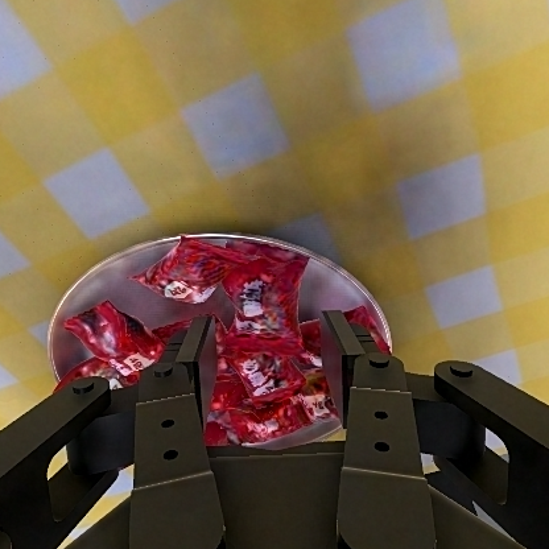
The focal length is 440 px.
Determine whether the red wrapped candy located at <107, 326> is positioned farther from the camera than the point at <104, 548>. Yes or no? yes
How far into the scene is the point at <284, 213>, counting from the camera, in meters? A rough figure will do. 0.16 m
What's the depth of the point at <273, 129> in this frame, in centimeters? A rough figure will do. 14 cm
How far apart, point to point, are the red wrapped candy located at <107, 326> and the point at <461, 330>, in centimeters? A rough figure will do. 15 cm
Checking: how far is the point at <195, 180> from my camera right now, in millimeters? 147 mm
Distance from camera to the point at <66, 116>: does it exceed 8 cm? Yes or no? yes
